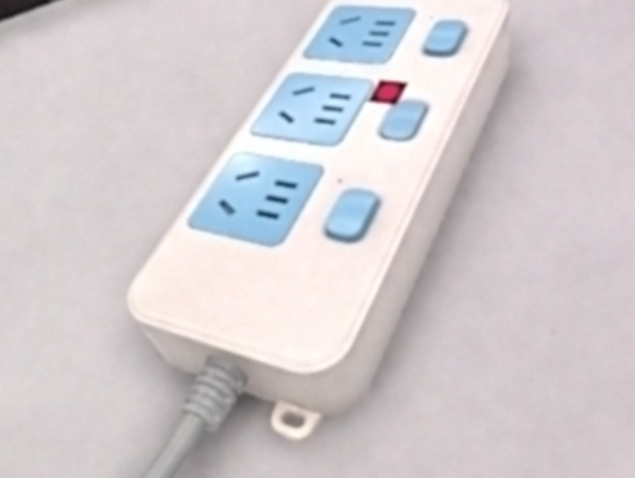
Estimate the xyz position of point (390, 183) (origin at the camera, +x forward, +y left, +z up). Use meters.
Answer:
(0.196, -0.021, 0.016)

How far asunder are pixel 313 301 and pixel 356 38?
0.117 m

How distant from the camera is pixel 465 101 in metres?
0.215

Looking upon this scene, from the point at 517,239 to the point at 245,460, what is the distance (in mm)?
107

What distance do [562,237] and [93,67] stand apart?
0.242 m

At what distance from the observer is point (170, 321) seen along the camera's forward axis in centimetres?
18.0

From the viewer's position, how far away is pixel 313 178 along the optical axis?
0.204 m

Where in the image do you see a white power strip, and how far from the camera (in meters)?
(333,194), 0.198 meters

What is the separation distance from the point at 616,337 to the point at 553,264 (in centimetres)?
2.9

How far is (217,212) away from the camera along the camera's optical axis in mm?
203

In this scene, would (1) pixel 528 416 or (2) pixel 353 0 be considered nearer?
(1) pixel 528 416

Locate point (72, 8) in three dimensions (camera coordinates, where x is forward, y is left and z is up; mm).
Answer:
(379, 141, 133)

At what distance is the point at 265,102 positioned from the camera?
0.768 feet

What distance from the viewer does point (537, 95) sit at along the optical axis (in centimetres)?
25.1

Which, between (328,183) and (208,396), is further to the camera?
(328,183)

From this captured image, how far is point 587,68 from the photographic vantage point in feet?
0.835

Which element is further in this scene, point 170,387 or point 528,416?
point 170,387

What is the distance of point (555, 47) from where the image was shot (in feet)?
0.874
